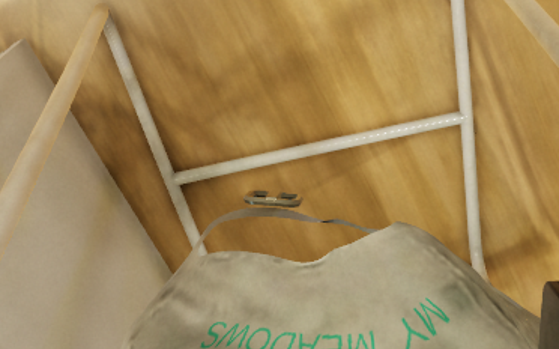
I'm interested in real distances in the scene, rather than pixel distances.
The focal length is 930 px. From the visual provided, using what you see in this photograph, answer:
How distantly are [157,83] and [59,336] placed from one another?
441mm

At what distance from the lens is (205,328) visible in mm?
269

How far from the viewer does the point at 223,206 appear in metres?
1.339

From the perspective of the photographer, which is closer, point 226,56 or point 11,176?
point 11,176

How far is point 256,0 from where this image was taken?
1235 mm

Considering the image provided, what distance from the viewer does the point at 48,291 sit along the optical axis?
974 mm

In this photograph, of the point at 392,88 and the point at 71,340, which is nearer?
the point at 71,340

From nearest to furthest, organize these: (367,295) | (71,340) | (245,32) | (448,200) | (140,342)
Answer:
(367,295), (140,342), (71,340), (245,32), (448,200)

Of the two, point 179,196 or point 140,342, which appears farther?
point 179,196

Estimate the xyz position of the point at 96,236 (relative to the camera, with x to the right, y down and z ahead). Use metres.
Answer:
(-0.230, 0.078, 1.163)

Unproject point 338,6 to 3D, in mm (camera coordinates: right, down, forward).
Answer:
(79, -222, 1238)

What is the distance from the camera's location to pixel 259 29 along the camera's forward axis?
124.9 centimetres

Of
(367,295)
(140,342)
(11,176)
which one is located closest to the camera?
(367,295)

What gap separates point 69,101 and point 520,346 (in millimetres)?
699

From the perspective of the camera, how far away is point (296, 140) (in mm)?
1303

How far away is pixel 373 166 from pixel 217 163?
22.2 cm

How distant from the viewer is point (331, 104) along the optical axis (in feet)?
4.215

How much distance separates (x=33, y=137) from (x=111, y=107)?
0.524m

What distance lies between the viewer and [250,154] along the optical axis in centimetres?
131.1

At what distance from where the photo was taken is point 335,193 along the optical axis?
4.367 ft

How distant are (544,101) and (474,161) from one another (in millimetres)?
126

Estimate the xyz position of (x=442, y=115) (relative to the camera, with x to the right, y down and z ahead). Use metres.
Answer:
(0.225, -0.082, 1.280)

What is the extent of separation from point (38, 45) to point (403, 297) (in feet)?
3.569
